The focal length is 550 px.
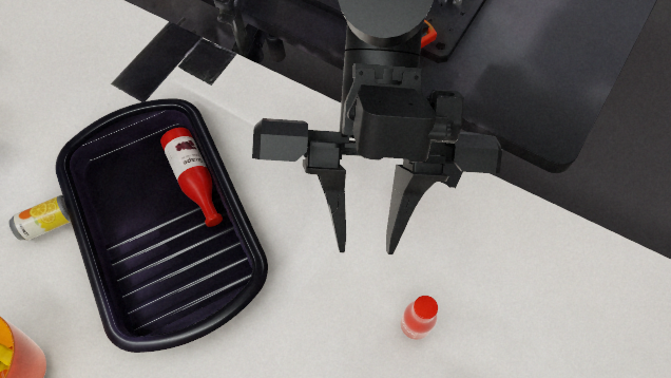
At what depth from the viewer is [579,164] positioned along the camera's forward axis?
138.8 centimetres

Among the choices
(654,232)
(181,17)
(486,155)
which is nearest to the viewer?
(486,155)

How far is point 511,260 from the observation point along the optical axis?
0.53 metres

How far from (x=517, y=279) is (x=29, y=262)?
1.548 ft

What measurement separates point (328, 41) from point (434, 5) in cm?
12.3

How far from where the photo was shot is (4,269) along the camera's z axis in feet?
1.77

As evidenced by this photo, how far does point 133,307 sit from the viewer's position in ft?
1.69

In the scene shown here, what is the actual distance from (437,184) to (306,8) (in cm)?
25.0

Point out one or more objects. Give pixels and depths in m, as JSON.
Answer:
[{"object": "red bottle", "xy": [200, 188], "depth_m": 0.537}, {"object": "small can", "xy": [57, 211], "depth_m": 0.535}]

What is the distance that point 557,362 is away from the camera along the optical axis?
48.7 centimetres

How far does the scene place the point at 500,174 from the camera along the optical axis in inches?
54.44

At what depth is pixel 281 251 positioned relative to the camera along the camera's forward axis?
0.54 metres

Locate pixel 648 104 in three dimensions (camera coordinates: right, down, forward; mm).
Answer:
(823, -223, 1455)

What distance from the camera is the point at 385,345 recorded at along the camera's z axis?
1.633ft

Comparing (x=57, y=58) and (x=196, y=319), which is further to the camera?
(x=57, y=58)

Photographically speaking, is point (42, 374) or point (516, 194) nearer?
point (42, 374)

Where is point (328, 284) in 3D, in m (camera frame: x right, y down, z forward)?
(-0.006, 0.090, 0.523)

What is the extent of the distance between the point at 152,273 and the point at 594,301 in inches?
16.32
